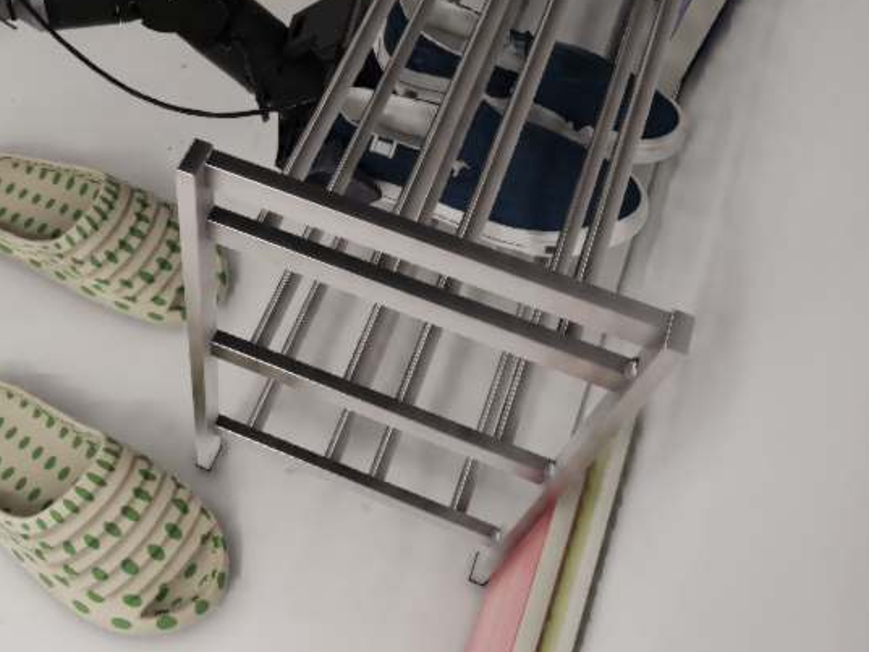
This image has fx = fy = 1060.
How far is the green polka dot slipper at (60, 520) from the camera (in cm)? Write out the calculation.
Real span ≈ 11.1 cm
Opposite edges: (22, 564), (129, 444)
Span in the image = √((129 − 22)² + (564 − 444)²) = 161 px
Depth = focal length × real span / span in the image = 1060 × 11.1 / 161 = 73.1 cm
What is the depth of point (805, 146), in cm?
48.1
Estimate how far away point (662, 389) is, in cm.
58.2
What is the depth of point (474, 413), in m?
0.846
